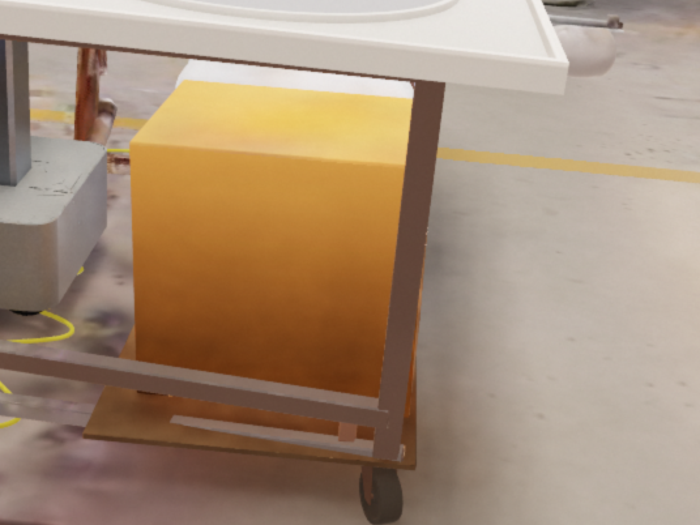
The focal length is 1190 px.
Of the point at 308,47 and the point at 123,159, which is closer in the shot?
the point at 308,47

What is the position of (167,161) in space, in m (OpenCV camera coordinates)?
(-0.279, -0.155, 1.834)

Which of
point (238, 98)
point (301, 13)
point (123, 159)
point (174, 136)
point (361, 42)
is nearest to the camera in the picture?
point (361, 42)

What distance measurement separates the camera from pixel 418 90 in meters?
1.63

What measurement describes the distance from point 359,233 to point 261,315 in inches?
8.60

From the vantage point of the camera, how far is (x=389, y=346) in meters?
1.80

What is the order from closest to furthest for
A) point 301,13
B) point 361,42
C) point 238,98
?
point 361,42 → point 301,13 → point 238,98

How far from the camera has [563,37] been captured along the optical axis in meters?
1.57

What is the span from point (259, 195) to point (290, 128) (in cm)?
14.8

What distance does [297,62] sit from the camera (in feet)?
4.37

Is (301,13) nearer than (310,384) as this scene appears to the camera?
Yes

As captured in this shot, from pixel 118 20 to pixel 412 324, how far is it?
680 mm

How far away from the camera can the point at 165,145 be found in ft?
5.99

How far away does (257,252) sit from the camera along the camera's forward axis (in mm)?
1881

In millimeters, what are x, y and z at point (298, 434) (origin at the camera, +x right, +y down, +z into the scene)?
(-83, 278, 1924)

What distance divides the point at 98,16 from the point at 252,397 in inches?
29.35

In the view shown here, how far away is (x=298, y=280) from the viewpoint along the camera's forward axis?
1.89 metres

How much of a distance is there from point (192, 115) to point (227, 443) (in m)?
0.54

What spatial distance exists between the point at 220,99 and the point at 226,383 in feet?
1.64

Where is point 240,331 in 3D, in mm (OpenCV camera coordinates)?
(-177, 112, 1941)

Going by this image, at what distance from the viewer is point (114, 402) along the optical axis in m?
1.98

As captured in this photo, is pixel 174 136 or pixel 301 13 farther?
pixel 174 136

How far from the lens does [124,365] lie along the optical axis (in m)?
1.91
